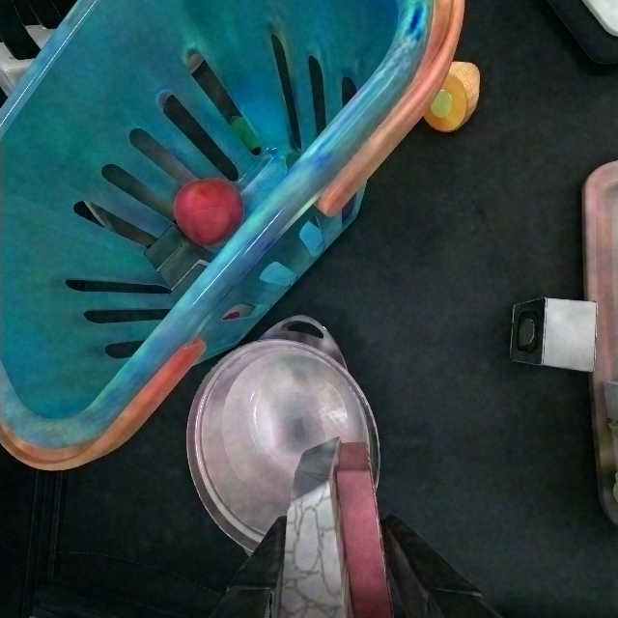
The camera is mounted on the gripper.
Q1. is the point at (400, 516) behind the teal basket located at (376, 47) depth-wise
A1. Yes

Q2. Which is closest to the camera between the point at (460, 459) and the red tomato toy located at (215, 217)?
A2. point at (460, 459)

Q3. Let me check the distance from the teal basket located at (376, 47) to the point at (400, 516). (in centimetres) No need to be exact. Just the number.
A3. 26

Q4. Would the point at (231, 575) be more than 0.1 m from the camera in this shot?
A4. Yes

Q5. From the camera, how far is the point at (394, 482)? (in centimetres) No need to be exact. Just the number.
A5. 18

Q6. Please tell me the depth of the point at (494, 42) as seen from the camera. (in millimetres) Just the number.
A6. 198

